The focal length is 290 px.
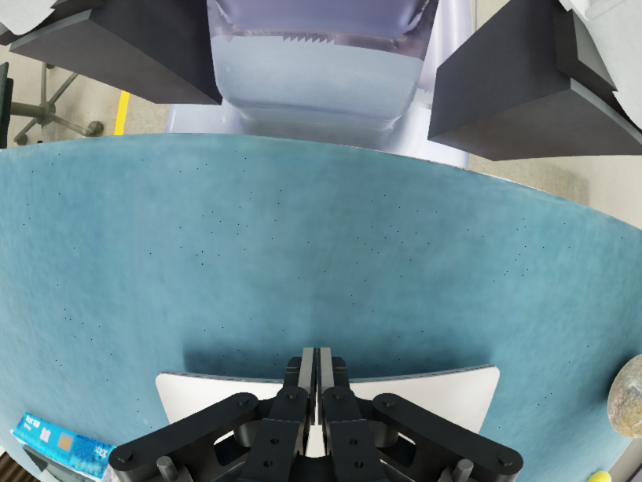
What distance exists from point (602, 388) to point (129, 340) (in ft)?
1.50

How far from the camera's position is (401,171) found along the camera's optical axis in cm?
14.7

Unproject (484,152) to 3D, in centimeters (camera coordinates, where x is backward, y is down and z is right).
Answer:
(-41.8, -15.0, 27.1)

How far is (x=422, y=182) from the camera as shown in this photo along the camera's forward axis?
5.81 inches

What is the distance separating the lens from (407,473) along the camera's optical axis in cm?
7.7

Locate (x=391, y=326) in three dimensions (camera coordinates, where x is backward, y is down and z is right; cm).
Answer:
(-16.4, 5.1, 4.2)

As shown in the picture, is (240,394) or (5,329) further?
(5,329)

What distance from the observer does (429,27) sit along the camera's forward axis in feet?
0.79

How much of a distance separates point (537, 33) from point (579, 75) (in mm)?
78

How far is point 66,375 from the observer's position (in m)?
0.18

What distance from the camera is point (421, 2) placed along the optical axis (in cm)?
18.2

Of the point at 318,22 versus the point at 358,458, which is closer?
the point at 358,458

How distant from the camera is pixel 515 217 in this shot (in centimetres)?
15.0

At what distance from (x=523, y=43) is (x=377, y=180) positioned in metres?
0.23

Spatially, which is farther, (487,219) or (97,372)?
(97,372)

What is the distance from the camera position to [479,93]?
0.28 m

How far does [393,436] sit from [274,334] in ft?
0.32
